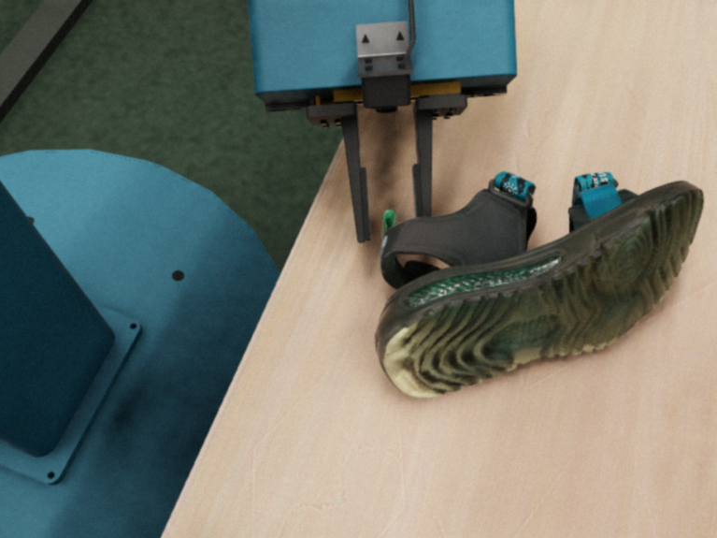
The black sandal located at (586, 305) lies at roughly 35.0 cm from the camera.
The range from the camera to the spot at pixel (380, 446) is 35.7 cm.
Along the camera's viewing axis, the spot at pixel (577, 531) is 34.4 cm out.
